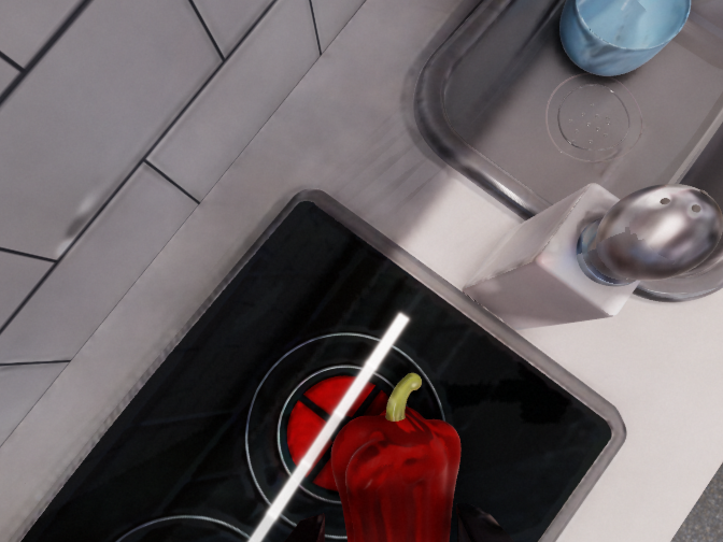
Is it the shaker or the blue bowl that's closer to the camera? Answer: shaker
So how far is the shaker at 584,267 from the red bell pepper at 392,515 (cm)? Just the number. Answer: 9.9
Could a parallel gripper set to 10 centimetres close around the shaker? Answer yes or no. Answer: Yes
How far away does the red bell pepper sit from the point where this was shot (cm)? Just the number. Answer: 9.5
